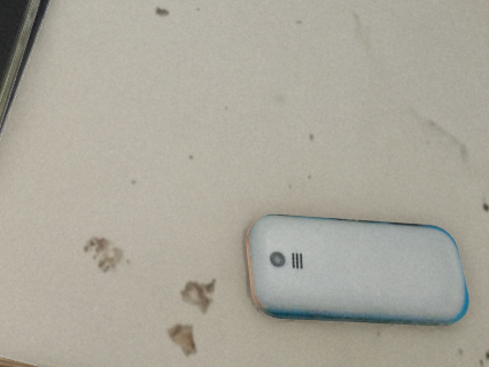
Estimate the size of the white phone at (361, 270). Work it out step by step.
Real size ≈ 11.9 cm
Edge pixels: (248, 265), (463, 275)
Size in pixels = √((463 − 248)² + (275 − 265)²) = 215 px
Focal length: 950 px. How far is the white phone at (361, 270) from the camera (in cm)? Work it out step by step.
Depth = focal length × real size ÷ size in pixels = 950 × 11.9 ÷ 215 = 52.6 cm
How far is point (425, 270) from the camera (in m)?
0.51
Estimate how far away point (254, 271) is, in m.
0.50
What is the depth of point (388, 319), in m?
0.50
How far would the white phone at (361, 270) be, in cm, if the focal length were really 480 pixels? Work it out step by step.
Depth = focal length × real size ÷ size in pixels = 480 × 11.9 ÷ 215 = 26.6 cm
